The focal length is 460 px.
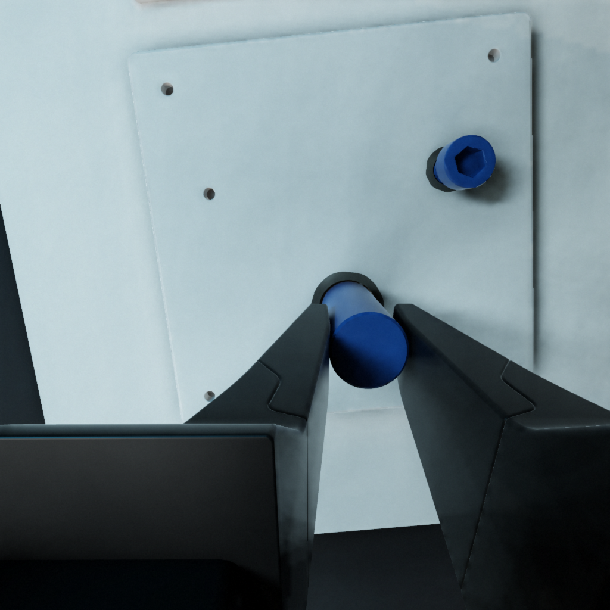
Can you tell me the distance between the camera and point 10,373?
15.7 cm

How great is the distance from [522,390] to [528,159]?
0.090 m

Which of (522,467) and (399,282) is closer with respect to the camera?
(522,467)

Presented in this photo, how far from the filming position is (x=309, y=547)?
0.242 ft

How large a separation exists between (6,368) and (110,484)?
0.485ft

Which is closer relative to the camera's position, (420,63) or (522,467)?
(522,467)

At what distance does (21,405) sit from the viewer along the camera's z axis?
0.159 meters

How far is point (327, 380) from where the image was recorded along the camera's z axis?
93 mm

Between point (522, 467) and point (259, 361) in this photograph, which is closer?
point (522, 467)

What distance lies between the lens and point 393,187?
0.131 meters

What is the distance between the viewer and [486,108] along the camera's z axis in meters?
0.127

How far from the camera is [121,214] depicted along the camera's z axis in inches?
5.55

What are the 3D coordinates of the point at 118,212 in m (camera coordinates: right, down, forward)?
(-0.058, -0.028, 0.141)

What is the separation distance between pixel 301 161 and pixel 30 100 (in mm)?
83

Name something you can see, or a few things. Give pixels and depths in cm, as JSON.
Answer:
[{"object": "small blue bolt", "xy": [466, 155], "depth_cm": 11.6}]

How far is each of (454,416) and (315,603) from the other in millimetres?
138

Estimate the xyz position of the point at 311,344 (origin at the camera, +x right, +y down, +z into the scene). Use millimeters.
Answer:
(1, 7, 82)

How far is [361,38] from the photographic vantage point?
12.4cm
